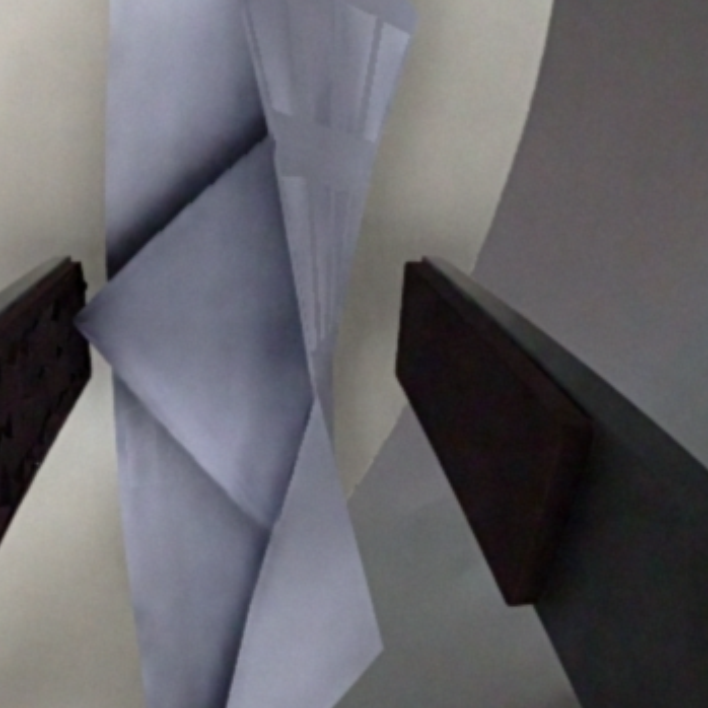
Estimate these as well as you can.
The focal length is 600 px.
Farther one, the white folded paper boat at (276, 61) or the surface at (595, 205)? Tell me briefly. -> The more distant is the surface at (595, 205).
Which is closest to the camera between the surface at (130, 648) and the surface at (248, 114)? Tell me briefly. -> Going with the surface at (248, 114).
Looking from the camera, how much further away is the surface at (686, 199) than the surface at (230, 524) (m)? Tell me briefly. -> The surface at (686, 199) is farther by 0.769m.
